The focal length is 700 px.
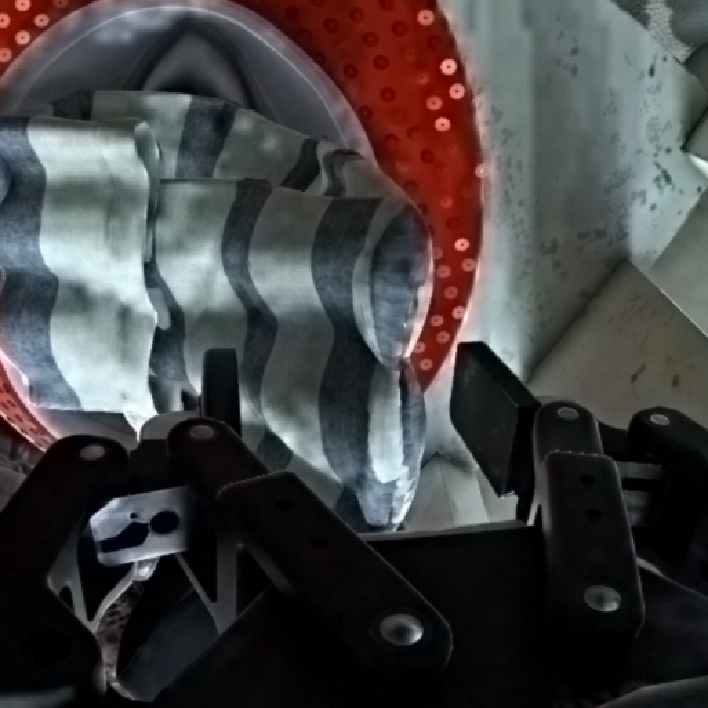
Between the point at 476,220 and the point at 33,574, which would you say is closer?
the point at 33,574

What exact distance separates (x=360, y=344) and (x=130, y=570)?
7.0cm

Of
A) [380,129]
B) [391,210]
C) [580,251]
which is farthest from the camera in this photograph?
[580,251]

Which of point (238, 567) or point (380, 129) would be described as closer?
point (238, 567)

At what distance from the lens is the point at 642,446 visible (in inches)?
5.04

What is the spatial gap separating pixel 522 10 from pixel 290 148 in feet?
0.43

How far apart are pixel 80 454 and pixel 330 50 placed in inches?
5.64

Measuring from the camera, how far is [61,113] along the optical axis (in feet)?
0.74

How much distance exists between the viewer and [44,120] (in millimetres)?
181

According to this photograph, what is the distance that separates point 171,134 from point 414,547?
20.3cm

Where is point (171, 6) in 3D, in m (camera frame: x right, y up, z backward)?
(-0.056, 0.113, -0.203)

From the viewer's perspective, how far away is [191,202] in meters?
0.19

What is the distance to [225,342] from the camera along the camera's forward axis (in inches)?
7.86

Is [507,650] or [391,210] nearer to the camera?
[507,650]

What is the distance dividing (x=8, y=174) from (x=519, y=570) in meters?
0.19

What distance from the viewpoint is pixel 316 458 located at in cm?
17.0

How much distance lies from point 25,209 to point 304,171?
0.10m

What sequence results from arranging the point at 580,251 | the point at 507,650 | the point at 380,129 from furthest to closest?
1. the point at 580,251
2. the point at 380,129
3. the point at 507,650

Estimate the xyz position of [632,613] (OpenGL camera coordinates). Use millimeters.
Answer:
(34, -31, -77)

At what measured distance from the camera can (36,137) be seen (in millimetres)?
183

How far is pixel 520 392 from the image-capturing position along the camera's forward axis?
146mm

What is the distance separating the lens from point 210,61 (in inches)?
10.20

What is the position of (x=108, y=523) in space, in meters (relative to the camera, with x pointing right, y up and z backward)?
(-0.040, -0.029, -0.110)
